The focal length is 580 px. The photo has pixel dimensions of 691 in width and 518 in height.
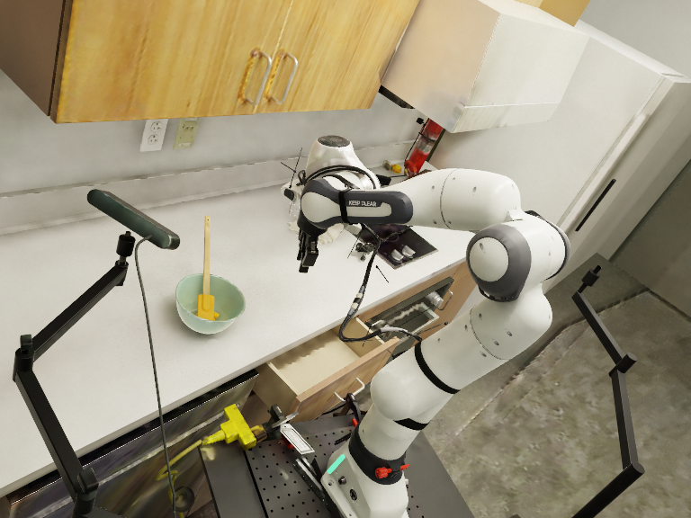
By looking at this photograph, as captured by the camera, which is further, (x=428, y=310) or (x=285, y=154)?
(x=428, y=310)

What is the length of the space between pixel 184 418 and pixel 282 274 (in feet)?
1.788

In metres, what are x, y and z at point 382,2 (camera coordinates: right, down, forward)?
(0.087, -0.598, 1.356)

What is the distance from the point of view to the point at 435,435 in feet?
8.883

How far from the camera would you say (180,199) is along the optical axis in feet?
5.873

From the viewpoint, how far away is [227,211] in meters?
1.848

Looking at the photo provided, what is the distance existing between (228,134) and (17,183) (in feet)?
2.056

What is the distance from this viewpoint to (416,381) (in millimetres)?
1038

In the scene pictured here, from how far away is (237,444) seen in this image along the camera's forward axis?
1.328m

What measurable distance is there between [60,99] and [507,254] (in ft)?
2.397

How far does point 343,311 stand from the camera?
66.08 inches

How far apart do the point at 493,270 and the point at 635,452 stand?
54.3cm

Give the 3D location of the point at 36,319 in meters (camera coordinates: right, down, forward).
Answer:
(-0.654, 0.129, 1.233)

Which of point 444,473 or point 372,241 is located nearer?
point 444,473

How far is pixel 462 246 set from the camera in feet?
7.610

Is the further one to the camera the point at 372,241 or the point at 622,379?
the point at 372,241

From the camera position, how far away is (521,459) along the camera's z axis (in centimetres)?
281.2
